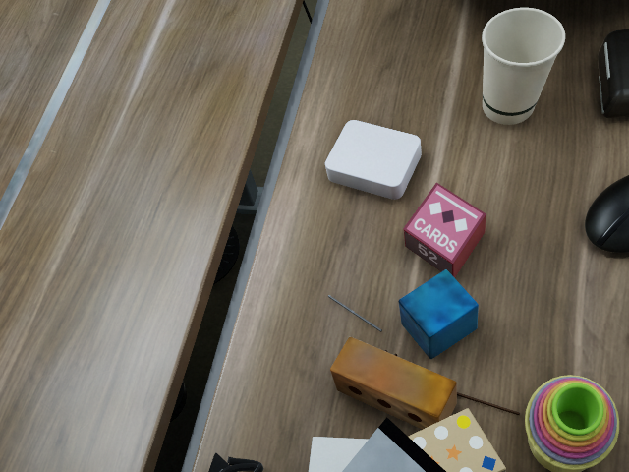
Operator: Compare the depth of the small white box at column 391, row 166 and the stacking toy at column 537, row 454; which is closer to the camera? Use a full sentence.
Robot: Out of the small white box at column 391, row 166 and the stacking toy at column 537, row 454, closest to the camera is the stacking toy.
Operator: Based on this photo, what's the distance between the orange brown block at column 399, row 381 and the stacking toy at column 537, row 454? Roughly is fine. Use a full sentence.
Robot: In the real scene, the orange brown block at column 399, row 381 and the stacking toy at column 537, row 454 are separated by 5 inches, point to point.
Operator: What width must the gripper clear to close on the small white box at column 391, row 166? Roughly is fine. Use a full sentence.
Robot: To grasp the small white box at column 391, row 166, the gripper must open about 4 inches.
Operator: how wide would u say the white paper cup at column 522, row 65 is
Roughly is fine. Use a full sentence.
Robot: The width of the white paper cup at column 522, row 65 is 3 inches.
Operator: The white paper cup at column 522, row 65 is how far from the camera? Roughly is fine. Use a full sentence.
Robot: By my estimate, the white paper cup at column 522, row 65 is 32 inches from the camera.
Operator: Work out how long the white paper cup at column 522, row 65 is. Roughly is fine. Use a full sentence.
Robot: Measured end to end, the white paper cup at column 522, row 65 is approximately 5 inches.
